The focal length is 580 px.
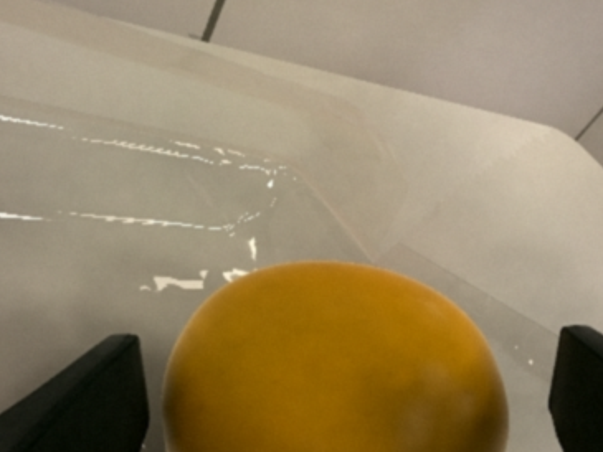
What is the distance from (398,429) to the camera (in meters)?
0.097

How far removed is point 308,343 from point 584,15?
436 mm

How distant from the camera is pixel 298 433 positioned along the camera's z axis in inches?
3.84

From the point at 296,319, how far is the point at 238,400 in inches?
0.68

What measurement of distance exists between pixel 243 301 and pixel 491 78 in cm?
39.1

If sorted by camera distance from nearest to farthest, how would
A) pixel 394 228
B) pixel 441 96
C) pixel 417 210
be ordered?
pixel 394 228 → pixel 417 210 → pixel 441 96

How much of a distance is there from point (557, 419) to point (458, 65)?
13.75 inches

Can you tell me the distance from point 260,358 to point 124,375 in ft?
0.088

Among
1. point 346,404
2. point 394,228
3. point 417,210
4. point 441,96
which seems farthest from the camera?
point 441,96

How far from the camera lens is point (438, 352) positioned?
105 millimetres

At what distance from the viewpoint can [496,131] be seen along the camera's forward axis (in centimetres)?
44.2

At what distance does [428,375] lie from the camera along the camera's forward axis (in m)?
0.101

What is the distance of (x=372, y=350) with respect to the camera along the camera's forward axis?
0.332 feet

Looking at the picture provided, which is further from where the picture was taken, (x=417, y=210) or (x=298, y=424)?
(x=417, y=210)

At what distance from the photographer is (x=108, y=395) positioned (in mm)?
105

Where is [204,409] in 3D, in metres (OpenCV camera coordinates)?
(-0.018, 0.033, 0.107)

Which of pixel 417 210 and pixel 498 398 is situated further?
pixel 417 210

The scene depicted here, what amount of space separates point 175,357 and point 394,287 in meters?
0.046

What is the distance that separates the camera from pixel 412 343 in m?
0.103

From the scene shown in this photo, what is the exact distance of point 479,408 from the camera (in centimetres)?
10.5

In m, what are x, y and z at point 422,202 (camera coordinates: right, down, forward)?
(0.064, -0.013, 0.306)

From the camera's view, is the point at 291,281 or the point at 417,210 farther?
the point at 417,210

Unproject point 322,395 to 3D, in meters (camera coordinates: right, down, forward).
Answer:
(0.004, 0.029, 0.098)
